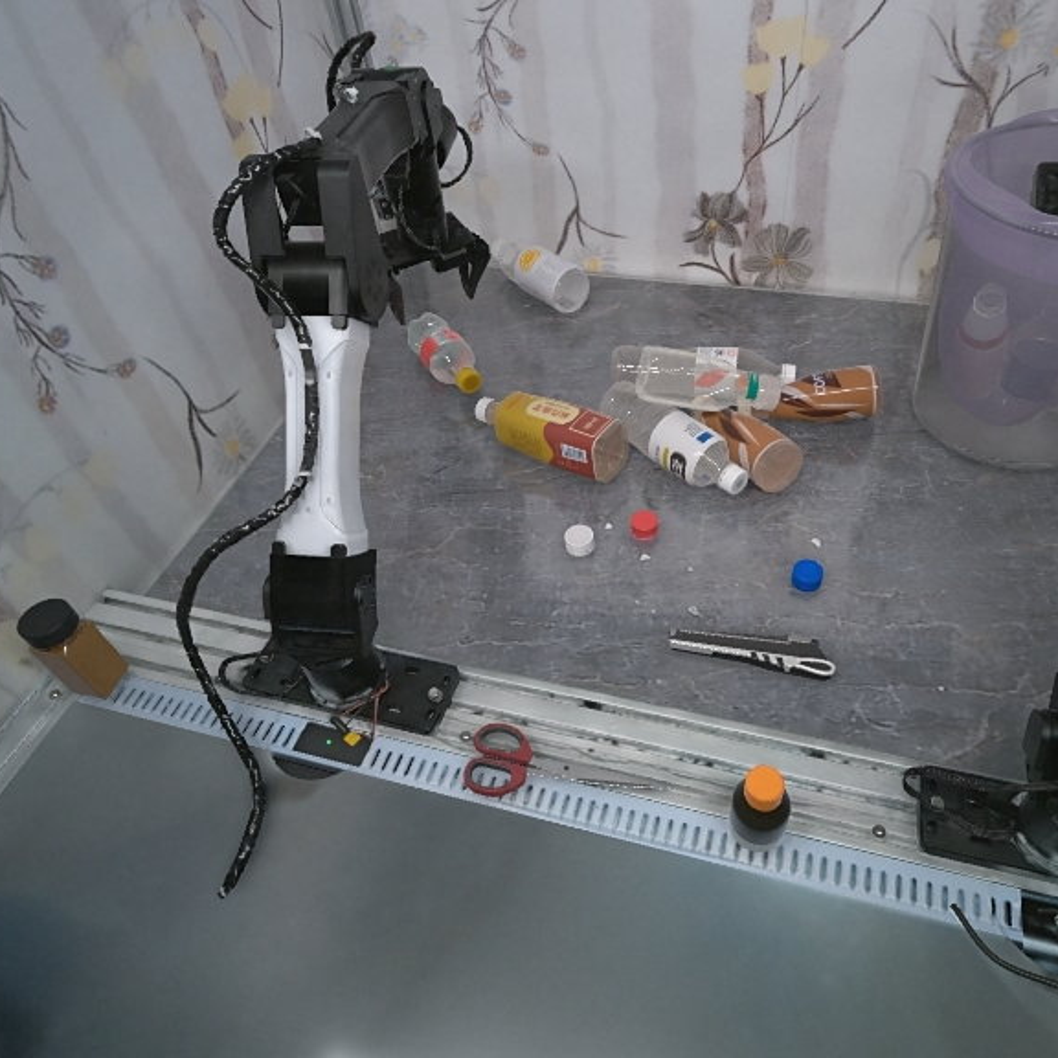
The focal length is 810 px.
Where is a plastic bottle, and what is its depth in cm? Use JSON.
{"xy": [581, 438], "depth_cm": 88.6}
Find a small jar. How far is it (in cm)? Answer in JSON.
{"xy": [90, 662], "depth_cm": 73.3}
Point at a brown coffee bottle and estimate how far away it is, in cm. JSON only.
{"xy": [834, 384], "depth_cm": 92.9}
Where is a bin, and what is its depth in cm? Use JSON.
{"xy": [1014, 346], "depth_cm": 79.2}
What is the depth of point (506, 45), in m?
1.081
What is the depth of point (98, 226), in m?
0.800
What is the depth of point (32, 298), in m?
0.745
